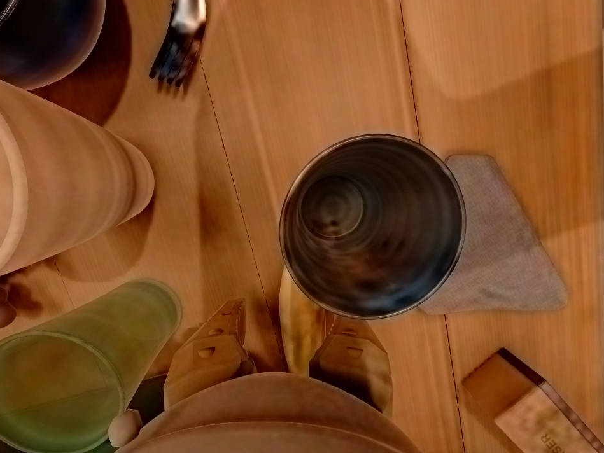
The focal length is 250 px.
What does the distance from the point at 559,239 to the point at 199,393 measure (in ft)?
0.942

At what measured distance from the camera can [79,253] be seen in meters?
0.194

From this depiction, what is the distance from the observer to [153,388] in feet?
0.619

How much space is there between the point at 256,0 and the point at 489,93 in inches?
7.20

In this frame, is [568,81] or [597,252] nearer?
[568,81]

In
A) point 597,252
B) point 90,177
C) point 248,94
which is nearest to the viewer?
point 90,177

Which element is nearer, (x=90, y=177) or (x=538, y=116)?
(x=90, y=177)

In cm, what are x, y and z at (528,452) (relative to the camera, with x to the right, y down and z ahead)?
(17.8, 17.7, 19.9)

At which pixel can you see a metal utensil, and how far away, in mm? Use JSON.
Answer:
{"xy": [184, 49], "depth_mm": 168}

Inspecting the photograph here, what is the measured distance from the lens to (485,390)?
211mm

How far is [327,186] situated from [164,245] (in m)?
0.136

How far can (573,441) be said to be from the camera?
0.200m

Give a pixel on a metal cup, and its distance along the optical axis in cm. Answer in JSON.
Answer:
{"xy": [349, 205], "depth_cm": 19.5}

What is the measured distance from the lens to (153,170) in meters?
0.186

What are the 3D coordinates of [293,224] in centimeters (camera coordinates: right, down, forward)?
(-0.5, -0.1, 12.6)

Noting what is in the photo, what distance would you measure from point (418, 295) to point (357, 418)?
0.198 ft

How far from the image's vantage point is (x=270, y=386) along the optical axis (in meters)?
0.070

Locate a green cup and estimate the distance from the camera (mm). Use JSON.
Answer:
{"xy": [20, 388], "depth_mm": 136}

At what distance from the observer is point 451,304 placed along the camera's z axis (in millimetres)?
209

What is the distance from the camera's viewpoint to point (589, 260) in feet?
0.713

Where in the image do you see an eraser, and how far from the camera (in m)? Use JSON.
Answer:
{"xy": [528, 408], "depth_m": 0.192}
